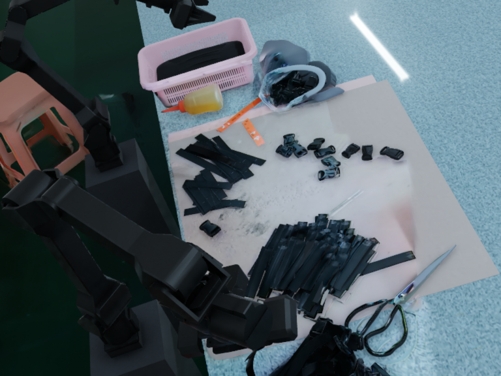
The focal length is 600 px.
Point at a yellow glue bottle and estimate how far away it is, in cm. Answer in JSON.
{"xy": [197, 100], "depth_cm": 154.0}
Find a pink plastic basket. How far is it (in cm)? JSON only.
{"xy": [234, 67], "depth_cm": 157.6}
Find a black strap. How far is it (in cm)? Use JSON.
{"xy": [206, 207], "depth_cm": 130.9}
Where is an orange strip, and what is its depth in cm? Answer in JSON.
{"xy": [252, 130], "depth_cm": 147.3}
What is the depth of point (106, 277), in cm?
100.1
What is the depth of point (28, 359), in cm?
208.8
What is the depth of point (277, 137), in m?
1.431
